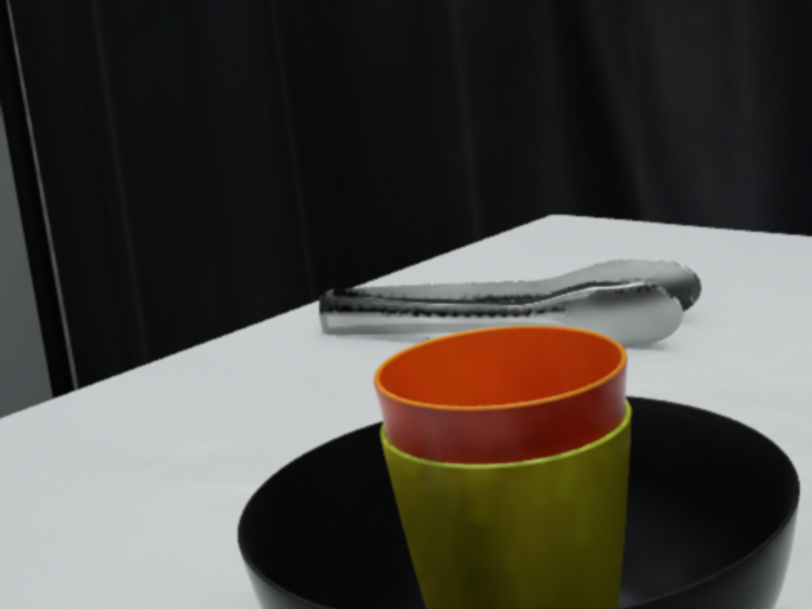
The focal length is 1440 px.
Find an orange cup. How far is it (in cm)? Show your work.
Pixel: (576, 378)
Endpoints: (379, 405), (625, 384)
Apparent size = √((625 - 379)² + (405 - 384)²) = 247 px
True size ≈ 7.2 cm
Depth = focal length × true size / apparent size = 1440 × 7.2 / 247 = 42.0 cm
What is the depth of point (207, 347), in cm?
87.1
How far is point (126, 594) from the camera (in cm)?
55.7
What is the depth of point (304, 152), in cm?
164.7
